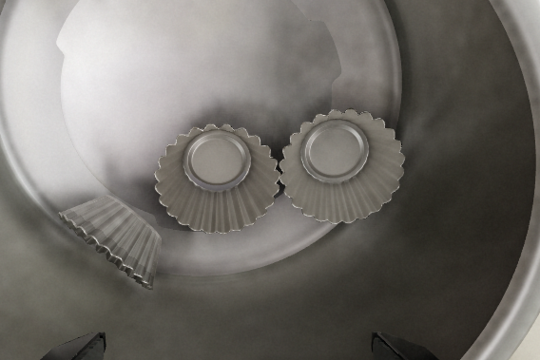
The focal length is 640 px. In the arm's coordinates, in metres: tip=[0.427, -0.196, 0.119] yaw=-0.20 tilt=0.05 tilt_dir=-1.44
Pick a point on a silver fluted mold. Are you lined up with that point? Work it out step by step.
Silver fluted mold: at (321, 165)
Spot straight below the gripper: (232, 157)
Offset right in the image ≈ 0.041 m
Offset up in the image ≈ -0.005 m
Image right, in the arm's axes = (cos(yaw), sin(yaw)) = (cos(-0.20), sin(-0.20)) = (0.980, -0.199)
Image up, in the arm's axes = (-sin(yaw), cos(yaw)) = (0.199, 0.980)
Move = offset right · image right + offset up · image up = 0.041 · (0.980, -0.199) + (-0.005) · (0.199, 0.980) = (0.039, -0.013) m
New position = tip + move = (0.427, -0.196) + (0.039, -0.013) = (0.466, -0.209) m
Length of the move = √(0.039² + (-0.013)²) = 0.041 m
Lined up (within 0.02 m)? 0.041 ≥ 0.02, so no
